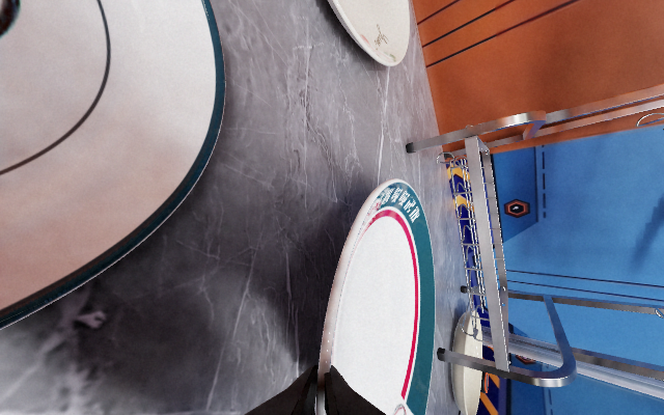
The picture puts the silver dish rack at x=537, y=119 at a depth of 243 mm.
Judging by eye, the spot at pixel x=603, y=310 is 496 mm from the camera.
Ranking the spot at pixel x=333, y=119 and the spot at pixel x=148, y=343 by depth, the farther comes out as the spot at pixel x=333, y=119.
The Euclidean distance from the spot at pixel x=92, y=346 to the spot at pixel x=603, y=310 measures 833 mm.
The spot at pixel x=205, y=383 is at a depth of 112 mm.
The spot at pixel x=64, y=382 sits 79 mm from the camera.
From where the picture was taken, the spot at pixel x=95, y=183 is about 77 mm away.
